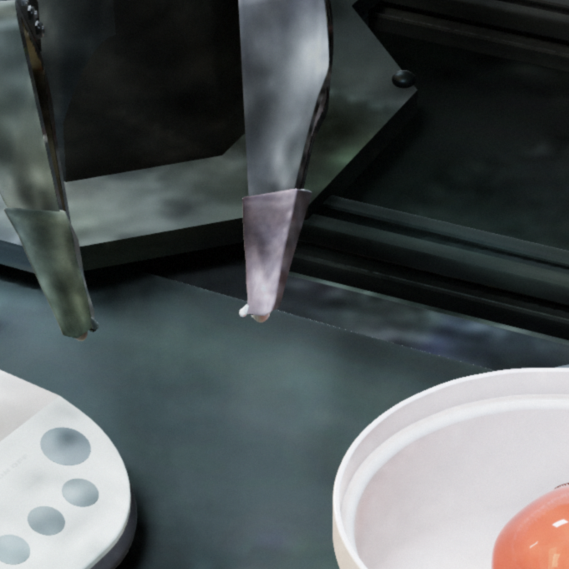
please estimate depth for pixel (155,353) Looks like 785 millimetres.
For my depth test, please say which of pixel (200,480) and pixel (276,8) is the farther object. Pixel (200,480) lies farther out.
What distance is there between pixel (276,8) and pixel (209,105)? About 239 millimetres.
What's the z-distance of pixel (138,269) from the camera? Estimated at 826 millimetres.
